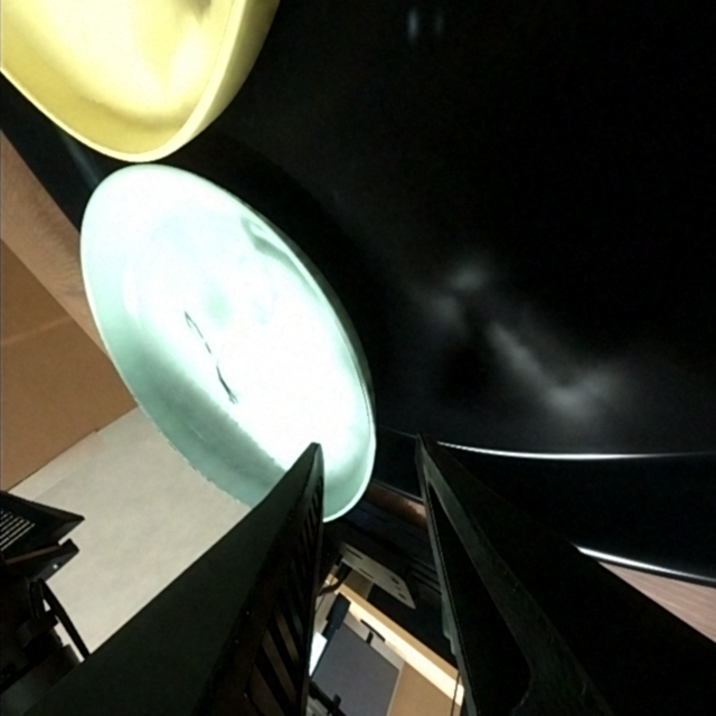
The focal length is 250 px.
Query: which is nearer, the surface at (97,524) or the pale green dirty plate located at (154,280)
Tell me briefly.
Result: The closer one is the pale green dirty plate located at (154,280).
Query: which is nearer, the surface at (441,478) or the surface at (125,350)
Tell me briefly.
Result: The closer one is the surface at (441,478).
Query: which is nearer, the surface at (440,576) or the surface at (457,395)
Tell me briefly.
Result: The closer one is the surface at (440,576).
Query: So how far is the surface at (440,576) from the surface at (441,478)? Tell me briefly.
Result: It's about 3.3 centimetres.
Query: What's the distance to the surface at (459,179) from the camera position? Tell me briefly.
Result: I'd estimate 6.0 centimetres.
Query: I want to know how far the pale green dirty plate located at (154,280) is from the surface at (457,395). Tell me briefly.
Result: Close to 16.9 centimetres.
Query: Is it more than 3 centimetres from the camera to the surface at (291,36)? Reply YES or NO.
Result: YES
